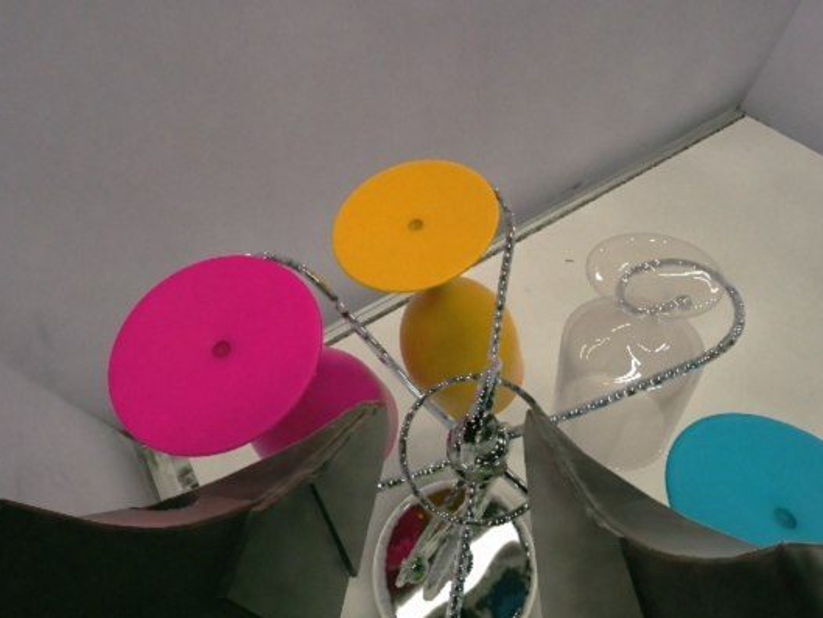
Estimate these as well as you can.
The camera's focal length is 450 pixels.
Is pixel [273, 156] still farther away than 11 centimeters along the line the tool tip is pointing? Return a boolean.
true
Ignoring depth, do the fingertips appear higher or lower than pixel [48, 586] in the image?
higher
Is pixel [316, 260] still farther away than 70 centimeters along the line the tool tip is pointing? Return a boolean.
false
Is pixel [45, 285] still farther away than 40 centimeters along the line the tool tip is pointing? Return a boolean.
false
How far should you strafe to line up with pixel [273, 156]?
left: 0.171 meters
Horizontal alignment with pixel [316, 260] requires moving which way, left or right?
left
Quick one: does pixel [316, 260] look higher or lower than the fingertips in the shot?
higher
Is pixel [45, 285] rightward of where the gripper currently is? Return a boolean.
false
